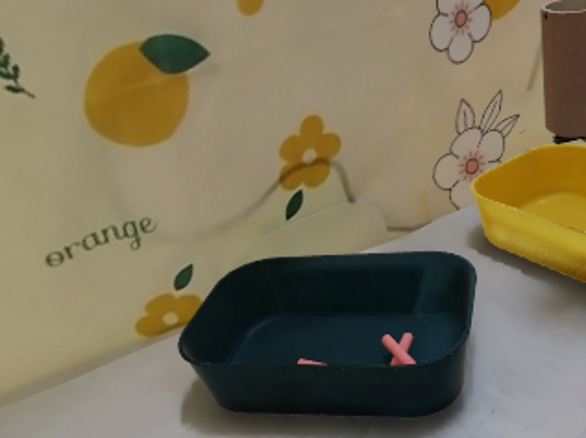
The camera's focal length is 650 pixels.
Question: what is distance of the yellow storage box @ (x=518, y=202) to the camera
Answer in millimeters.
Answer: 738 millimetres

Question: what is distance of point (x=559, y=207) to the camera
Answer in millimeters.
Answer: 726 millimetres

Question: what is distance of point (x=439, y=377) to the camera
Answer in millimeters.
Answer: 462 millimetres

Question: what is distance of the dark blue storage box @ (x=431, y=292) to the camera
Answer in millimeters.
Answer: 594 millimetres

Question: what is distance of point (x=344, y=322) to the camera
Answer in millimeters.
Answer: 622 millimetres

Question: what is distance of point (x=529, y=259) to the camera
Answer in millimeters.
Answer: 644 millimetres

Question: How distant is the dark blue storage box @ (x=431, y=292) from the yellow storage box @ (x=518, y=202) (millimeters)?
Answer: 215 millimetres

Question: Is point (x=464, y=265) less than 1300 millimetres from the camera? Return a boolean.
Answer: true

